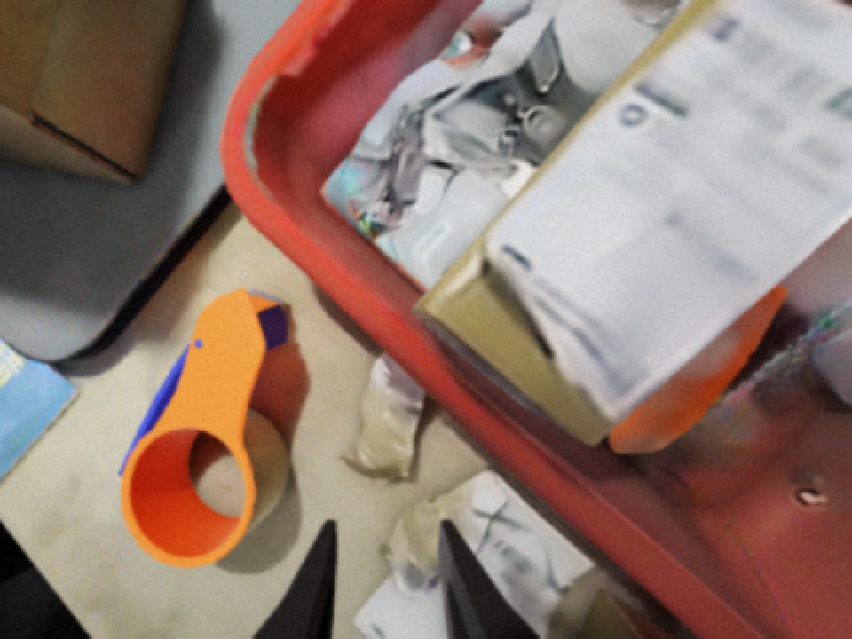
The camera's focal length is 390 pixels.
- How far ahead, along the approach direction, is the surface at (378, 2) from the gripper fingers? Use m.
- 0.165 m.
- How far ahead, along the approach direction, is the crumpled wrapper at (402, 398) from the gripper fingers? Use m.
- 0.114 m.
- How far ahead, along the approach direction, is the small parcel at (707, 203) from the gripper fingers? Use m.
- 0.034 m.
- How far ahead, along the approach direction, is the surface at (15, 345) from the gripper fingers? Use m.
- 0.160 m.
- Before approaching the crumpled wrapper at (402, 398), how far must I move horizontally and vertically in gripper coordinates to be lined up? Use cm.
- 1.3 cm to the right / 2.8 cm down.
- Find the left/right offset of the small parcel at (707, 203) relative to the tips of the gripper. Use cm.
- 9.4 cm to the right.
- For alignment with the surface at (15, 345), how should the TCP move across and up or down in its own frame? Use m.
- 0.258 m to the left / 0.014 m down.
